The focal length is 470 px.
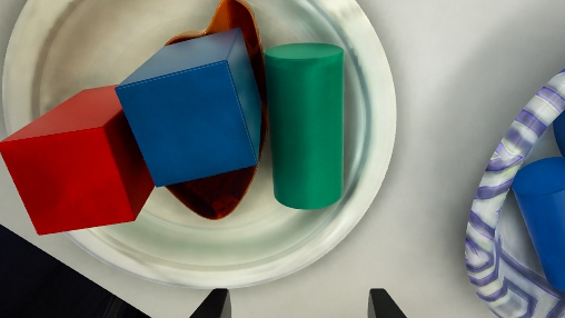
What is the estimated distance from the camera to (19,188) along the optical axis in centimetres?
13.4

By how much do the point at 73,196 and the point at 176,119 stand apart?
3.8cm

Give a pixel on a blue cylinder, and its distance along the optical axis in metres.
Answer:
(561, 214), 0.193 metres

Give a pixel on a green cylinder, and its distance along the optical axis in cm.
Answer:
[299, 174], 18.0 cm

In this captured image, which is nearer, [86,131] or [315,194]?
[86,131]

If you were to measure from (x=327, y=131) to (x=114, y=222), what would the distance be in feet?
0.263

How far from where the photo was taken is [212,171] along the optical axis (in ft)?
0.435

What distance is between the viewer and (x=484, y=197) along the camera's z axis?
0.183 meters

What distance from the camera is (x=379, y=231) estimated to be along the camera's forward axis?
9.04 inches

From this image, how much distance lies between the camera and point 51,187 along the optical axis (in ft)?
0.439

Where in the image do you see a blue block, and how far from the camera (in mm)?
(205, 78), 122 mm

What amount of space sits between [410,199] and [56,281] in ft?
3.569

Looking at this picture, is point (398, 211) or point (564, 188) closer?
point (564, 188)

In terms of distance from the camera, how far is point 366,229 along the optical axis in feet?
0.750

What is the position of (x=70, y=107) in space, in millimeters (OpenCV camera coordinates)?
(-68, -16, 157)

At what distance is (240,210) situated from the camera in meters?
0.219

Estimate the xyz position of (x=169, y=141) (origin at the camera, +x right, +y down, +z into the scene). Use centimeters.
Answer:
(-3.0, -0.4, 12.9)

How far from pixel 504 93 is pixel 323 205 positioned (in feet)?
0.321

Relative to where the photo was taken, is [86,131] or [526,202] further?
[526,202]

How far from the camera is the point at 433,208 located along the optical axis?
0.226m
